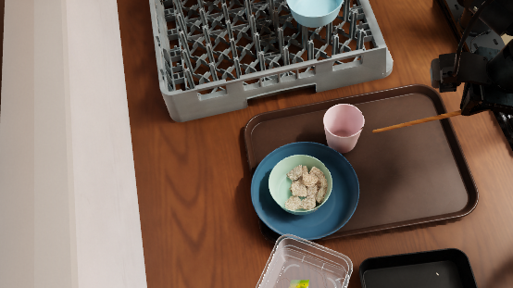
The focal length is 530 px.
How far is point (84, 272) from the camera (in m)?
0.70
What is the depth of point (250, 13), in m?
1.21
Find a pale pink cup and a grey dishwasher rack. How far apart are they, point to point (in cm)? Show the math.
Pale pink cup: pixel (348, 125), depth ≈ 106.7 cm
Grey dishwasher rack: pixel (273, 82), depth ≈ 110.1 cm
Offset across the image ≈ 17.4 cm
Depth offset = 110.1 - 106.7 = 3.4 cm
Distance = sqrt(offset across the image^2 + depth offset^2) = sqrt(17.4^2 + 3.4^2) = 17.7 cm
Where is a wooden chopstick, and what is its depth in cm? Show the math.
Pixel: (413, 123)
Edges: (372, 132), (461, 112)
Size in pixels = sqrt((461 - 372)^2 + (132 - 112)^2) = 91 px
Real size ≈ 15.0 cm
Distance from the camera = focal length * real size / size in pixels = 530 * 15.0 / 91 = 87.4 cm
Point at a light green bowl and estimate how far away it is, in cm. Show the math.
Pixel: (279, 171)
Edges: (278, 162), (322, 205)
Size in pixels = sqrt((322 - 278)^2 + (205 - 162)^2) = 62 px
Real size ≈ 11.7 cm
Distance from the camera = focal length * real size / size in pixels = 530 * 11.7 / 62 = 100.0 cm
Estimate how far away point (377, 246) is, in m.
0.97
